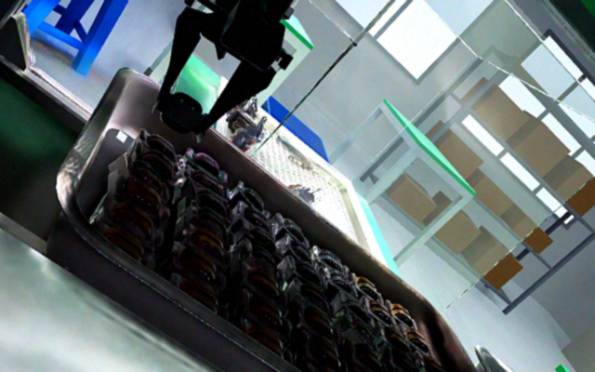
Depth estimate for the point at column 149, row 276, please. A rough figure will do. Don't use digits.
thirty-six centimetres
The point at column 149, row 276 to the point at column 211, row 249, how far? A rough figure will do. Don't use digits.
thirteen centimetres
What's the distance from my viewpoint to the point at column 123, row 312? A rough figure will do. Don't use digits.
thirty-three centimetres
